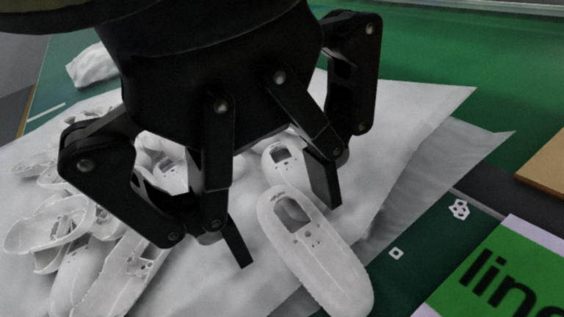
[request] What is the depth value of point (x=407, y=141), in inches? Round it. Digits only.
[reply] 10
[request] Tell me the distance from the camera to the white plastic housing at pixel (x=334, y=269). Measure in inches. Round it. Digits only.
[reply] 7
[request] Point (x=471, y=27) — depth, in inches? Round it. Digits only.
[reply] 17
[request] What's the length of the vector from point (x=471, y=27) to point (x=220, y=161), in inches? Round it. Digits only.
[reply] 19
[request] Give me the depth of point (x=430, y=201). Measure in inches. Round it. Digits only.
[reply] 9
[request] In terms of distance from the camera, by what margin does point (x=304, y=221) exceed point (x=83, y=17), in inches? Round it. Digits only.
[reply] 7
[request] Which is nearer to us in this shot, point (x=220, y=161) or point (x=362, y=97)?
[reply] point (x=220, y=161)
